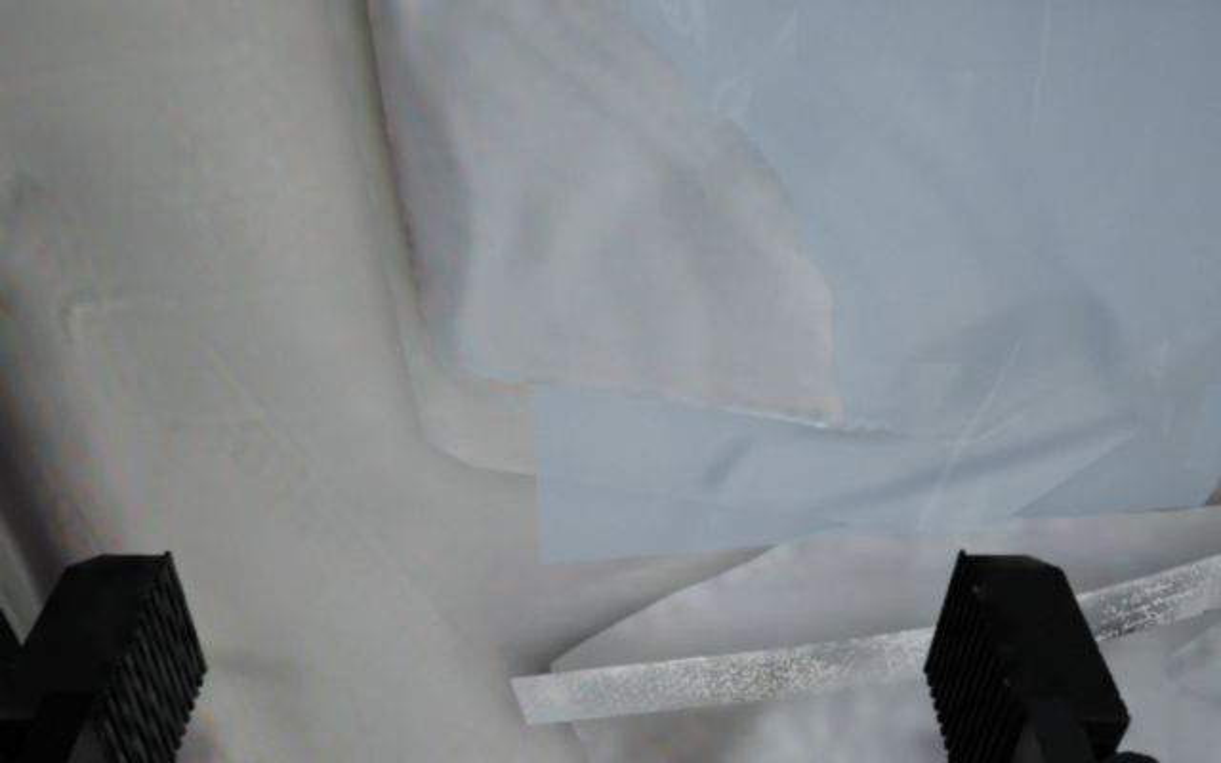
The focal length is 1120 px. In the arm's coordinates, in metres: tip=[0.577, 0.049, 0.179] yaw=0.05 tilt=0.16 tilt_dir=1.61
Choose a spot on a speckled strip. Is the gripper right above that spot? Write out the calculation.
Speckled strip: pixel (802, 664)
Spot straight below the gripper: (585, 206)
Offset right in the picture ~ 0.047 m
Offset up in the picture ~ -0.105 m
Picture right, in the arm's axes = (cos(yaw), sin(yaw)) = (cos(0.05), sin(0.05)) = (0.999, 0.050)
Picture up, in the arm's axes = (-sin(yaw), cos(yaw)) = (-0.050, 0.999)
Move = offset right * picture right + offset up * picture up = 0.047 * (0.999, 0.050) + (-0.105) * (-0.050, 0.999) = (0.052, -0.103) m
New position = tip + move = (0.577, 0.049) + (0.052, -0.103) = (0.629, -0.054) m
Length of the move = sqrt(0.052**2 + (-0.103)**2) = 0.115 m
Lined up (within 0.02 m)? 0.115 >= 0.02, so no
